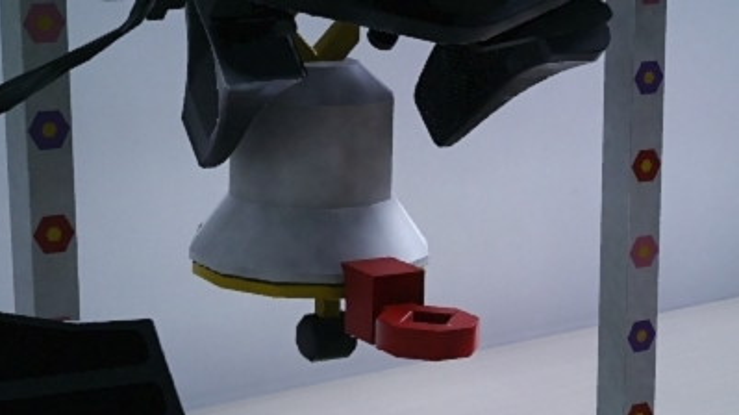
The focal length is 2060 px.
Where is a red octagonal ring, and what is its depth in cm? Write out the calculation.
Location: (397, 336)
Opposite edges: (376, 328), (479, 338)
Span in the image = sqrt((479 - 376)**2 + (338 - 328)**2) = 103 px
Physical span ~ 3.0 cm
Distance from the camera = focal length * physical span / span in the image = 2060 * 3.0 / 103 = 60.0 cm
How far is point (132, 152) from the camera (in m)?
0.959
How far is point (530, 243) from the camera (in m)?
1.127
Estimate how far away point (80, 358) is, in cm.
31.2
